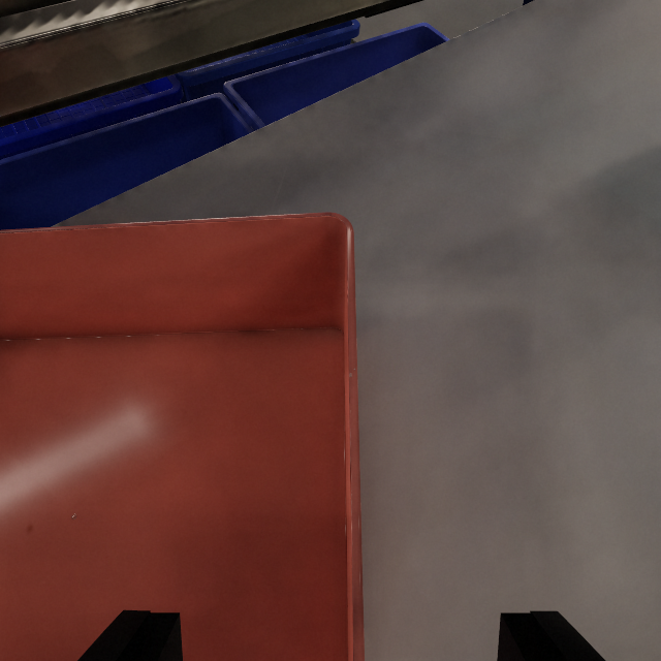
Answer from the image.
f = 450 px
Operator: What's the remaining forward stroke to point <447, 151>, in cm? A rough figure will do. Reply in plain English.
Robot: Depth-wise, along the approach, point <447, 151> lies in front of the fingers by 26 centimetres.
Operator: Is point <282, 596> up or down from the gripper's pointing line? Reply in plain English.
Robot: In the gripper's frame, pointing straight at point <282, 596> requires the gripper to move down.
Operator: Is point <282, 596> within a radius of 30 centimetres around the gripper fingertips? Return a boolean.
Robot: true
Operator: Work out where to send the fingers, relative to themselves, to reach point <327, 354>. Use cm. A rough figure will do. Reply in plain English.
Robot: To bring the fingertips to point <327, 354>, the gripper must move 0 centimetres left, 3 centimetres up and 17 centimetres forward.
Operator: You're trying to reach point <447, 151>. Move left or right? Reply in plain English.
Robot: To reach point <447, 151>, the hand has to go right.
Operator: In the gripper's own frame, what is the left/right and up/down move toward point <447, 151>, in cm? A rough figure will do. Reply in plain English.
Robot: Aligning the claw with point <447, 151> in gripper coordinates takes 8 centimetres right and 16 centimetres up.
